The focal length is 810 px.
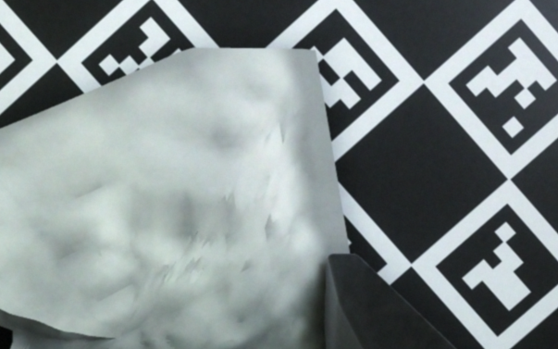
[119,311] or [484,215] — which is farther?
[484,215]

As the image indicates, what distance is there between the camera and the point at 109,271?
4.19 inches

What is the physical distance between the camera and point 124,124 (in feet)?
0.352

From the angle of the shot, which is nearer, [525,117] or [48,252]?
[48,252]

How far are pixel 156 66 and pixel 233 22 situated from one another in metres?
0.021

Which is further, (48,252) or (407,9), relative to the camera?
(407,9)

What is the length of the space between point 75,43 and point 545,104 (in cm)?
7.3

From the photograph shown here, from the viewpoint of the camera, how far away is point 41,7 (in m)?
0.124

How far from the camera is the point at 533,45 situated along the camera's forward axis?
0.416 ft

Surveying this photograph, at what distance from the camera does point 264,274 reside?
0.113 meters

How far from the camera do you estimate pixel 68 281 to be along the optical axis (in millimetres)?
104

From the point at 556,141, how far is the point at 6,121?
0.085 metres

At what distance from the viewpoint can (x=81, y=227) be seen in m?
0.105

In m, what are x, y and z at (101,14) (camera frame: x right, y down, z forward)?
(-0.027, -0.025, 0.124)

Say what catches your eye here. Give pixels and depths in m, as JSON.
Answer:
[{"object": "white crumpled wrapper", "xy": [176, 178], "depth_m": 0.109}]

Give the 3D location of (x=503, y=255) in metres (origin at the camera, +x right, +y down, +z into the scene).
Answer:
(0.035, 0.013, 0.127)

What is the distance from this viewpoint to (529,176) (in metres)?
0.127
